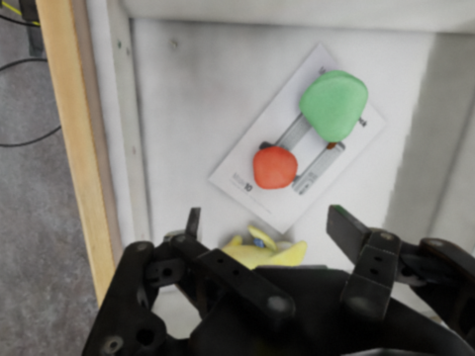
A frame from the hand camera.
(1) I want to touch the orange-red toy at (268, 171). How should I move, in my own frame?
a: right by 0.028 metres, then up by 0.002 metres, then forward by 0.098 metres
b: left by 0.028 metres, then up by 0.002 metres, then forward by 0.098 metres
Solution: a
(2) How far from the tips of my gripper is the green toy at (336, 88)?
a: 0.103 metres
b: 0.162 metres
c: 0.066 metres
d: 0.254 metres
Solution: b
(3) How far must you still advance to be level with the surface at (302, 120)?
a: 0.092 metres
b: 0.154 metres
c: 0.055 metres
d: 0.258 metres
Solution: b
(4) how far forward must the claw go to be level with the surface at (381, 53)
a: 0.422 metres
b: 0.174 metres
c: 0.271 metres
Solution: b
(5) Horizontal and vertical move so the jaws point at the surface at (381, 53)?
a: right by 0.177 metres, then up by 0.136 metres
b: left by 0.177 metres, then down by 0.136 metres
c: right by 0.177 metres, then down by 0.136 metres
d: left by 0.177 metres, then up by 0.136 metres
Solution: a
